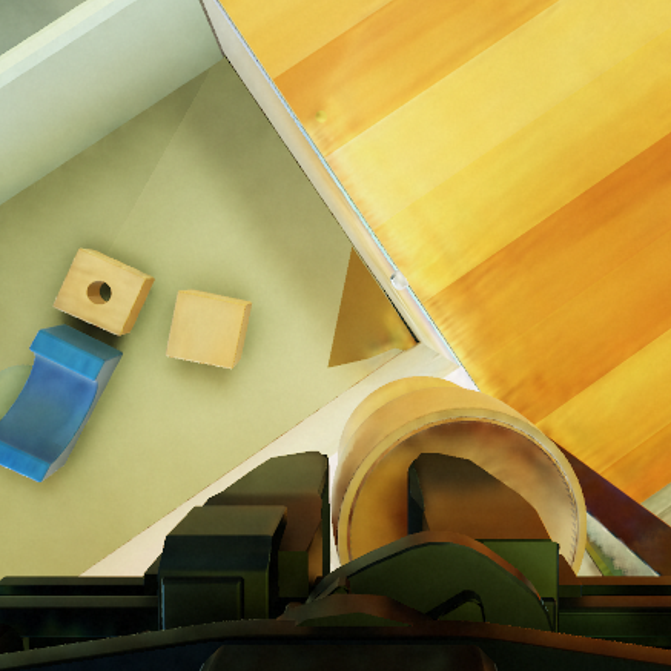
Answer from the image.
Operator: what is distance of the light wooden block at (x=200, y=315) to the camera
A: 28.6 cm
B: 62.4 cm
C: 297.4 cm
D: 136.2 cm
Robot: A: 28.6 cm
Operator: what is distance of the blue block at (x=65, y=375) to the camera
A: 30.1 cm
B: 14.4 cm
C: 6.9 cm
D: 3.3 cm
Robot: A: 30.1 cm
Operator: what is distance of the surface at (x=292, y=80) to the camera
A: 104.1 cm
B: 21.8 cm
C: 47.7 cm
Robot: B: 21.8 cm
Operator: what is distance of the pale wooden block at (x=137, y=287) to the camera
A: 6.8 cm
B: 14.2 cm
C: 29.7 cm
Robot: C: 29.7 cm
